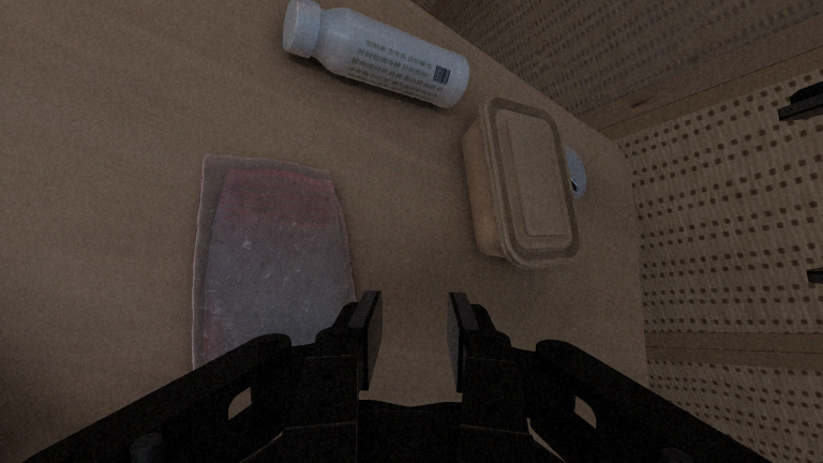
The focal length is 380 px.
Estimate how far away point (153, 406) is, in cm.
7.9
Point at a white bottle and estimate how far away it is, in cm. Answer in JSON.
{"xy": [383, 63], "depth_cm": 32.2}
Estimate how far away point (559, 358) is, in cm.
10.0
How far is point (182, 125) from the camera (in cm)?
26.4
